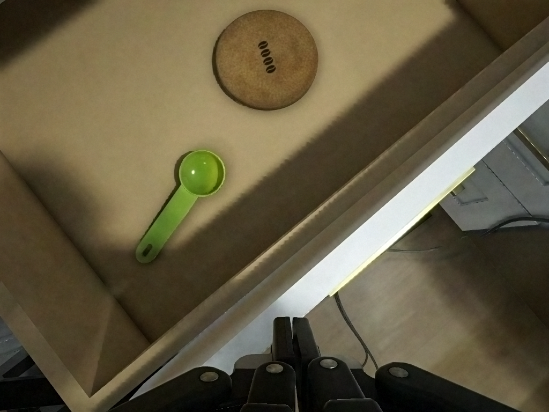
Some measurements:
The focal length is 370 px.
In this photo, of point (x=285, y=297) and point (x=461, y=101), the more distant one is point (x=461, y=101).
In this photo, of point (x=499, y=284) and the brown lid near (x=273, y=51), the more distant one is point (x=499, y=284).
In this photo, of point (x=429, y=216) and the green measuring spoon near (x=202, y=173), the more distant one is point (x=429, y=216).
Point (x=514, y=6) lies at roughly 32.6 cm from the camera.
